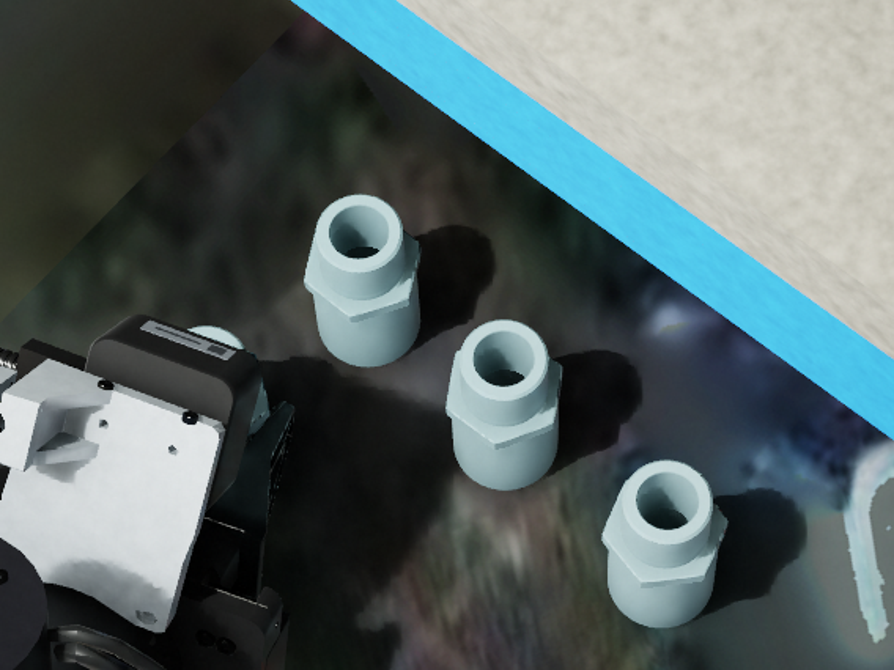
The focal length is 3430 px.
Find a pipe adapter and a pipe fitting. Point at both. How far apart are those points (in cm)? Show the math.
Pipe adapter: at (649, 541), depth ~ 94.6 cm
Pipe fitting: at (353, 293), depth ~ 99.4 cm
Offset across the image ~ 10.8 cm
Depth offset = 99.4 - 94.6 = 4.8 cm
Distance = sqrt(offset across the image**2 + depth offset**2) = sqrt(10.8**2 + 4.8**2) = 11.8 cm
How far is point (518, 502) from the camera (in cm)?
101.5
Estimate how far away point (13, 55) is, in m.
1.08
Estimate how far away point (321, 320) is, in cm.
102.0
